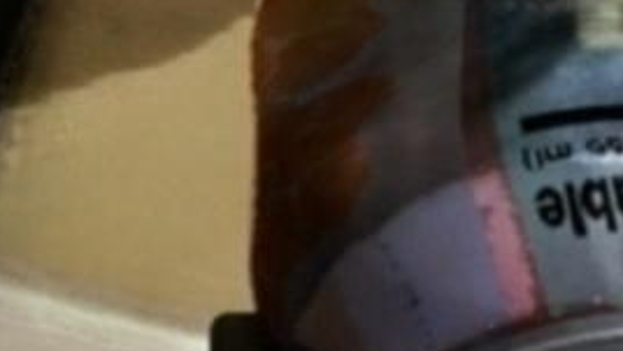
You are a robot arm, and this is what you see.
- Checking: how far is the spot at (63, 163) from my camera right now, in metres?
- Approx. 0.346 metres.
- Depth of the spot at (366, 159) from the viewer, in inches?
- Approx. 5.8 inches.
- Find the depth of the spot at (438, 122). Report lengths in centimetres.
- Approx. 14.6 centimetres.
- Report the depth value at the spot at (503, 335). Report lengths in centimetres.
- Approx. 13.2 centimetres.
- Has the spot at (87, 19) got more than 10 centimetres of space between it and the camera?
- Yes.
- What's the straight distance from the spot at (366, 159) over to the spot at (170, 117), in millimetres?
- Approx. 195 millimetres.
